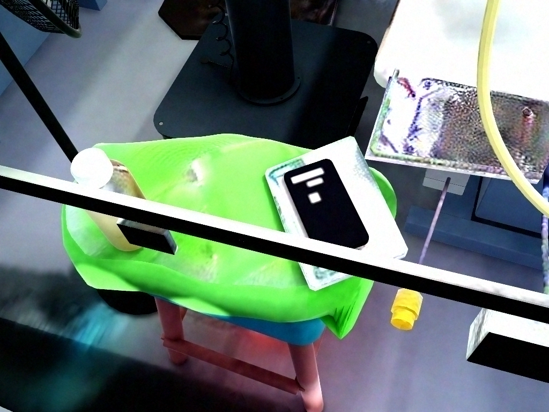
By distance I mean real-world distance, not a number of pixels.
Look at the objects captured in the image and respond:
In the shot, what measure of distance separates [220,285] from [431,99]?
1.379 ft

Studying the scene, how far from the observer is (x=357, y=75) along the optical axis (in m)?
1.539

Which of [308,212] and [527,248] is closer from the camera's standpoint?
[308,212]

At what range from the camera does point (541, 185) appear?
1284 mm

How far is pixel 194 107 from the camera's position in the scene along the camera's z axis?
1.527m

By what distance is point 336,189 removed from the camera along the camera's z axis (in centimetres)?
80.5

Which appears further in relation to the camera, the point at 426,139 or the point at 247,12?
the point at 247,12

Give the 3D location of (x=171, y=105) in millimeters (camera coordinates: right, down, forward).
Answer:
(-288, -281, 1537)

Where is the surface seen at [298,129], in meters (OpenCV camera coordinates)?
(0.064, -0.205, 1.457)

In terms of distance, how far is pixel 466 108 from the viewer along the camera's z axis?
81.1 cm

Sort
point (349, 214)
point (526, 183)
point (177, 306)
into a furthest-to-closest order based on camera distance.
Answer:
point (177, 306) → point (349, 214) → point (526, 183)

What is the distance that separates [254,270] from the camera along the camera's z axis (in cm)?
78.7

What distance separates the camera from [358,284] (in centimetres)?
82.3

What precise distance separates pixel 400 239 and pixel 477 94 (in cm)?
27.2

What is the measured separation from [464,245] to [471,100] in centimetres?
76.0

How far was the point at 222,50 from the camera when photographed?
5.365ft

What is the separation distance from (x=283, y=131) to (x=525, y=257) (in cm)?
71.8

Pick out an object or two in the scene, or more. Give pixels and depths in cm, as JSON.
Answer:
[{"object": "red stool", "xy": [303, 368], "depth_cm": 109.8}, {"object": "black phone", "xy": [333, 226], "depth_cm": 77.3}, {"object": "black pedestal fan", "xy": [39, 107], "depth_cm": 97.3}, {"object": "yellow hose", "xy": [483, 53], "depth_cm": 51.6}]
